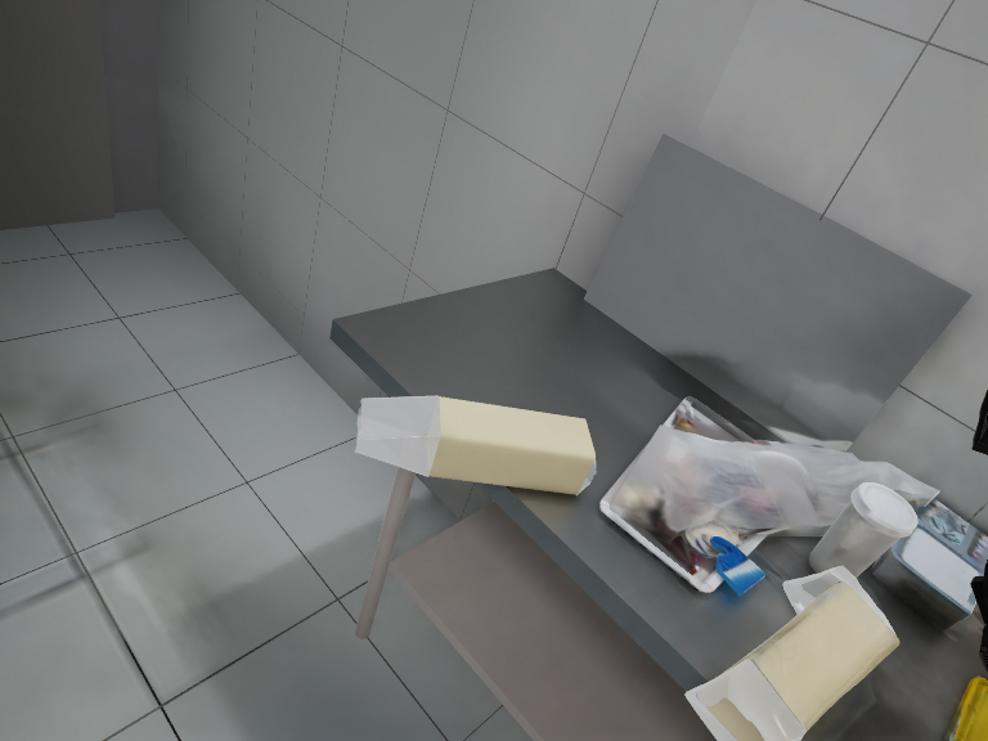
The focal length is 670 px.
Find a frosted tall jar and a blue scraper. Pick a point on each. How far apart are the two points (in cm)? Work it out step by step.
Frosted tall jar: at (847, 551), depth: about 89.9 cm
Blue scraper: at (744, 570), depth: about 88.2 cm
Gap in the image plane: about 14.7 cm
Depth gap = 89.9 - 88.2 = 1.7 cm
Distance = sqrt(gap in the image plane^2 + depth gap^2) = sqrt(14.7^2 + 1.7^2) = 14.8 cm
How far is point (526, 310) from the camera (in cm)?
131.6
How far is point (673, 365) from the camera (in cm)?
129.9
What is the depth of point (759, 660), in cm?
68.5
